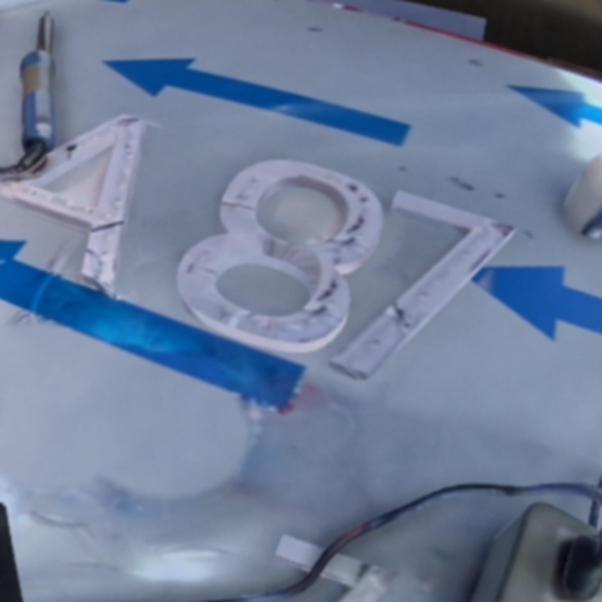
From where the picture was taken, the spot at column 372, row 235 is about 408 mm away.
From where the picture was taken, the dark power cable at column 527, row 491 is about 251 mm away.
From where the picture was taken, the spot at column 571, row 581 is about 232 mm away.
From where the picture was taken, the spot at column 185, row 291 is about 369 mm away.
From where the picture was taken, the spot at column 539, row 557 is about 252 mm away.
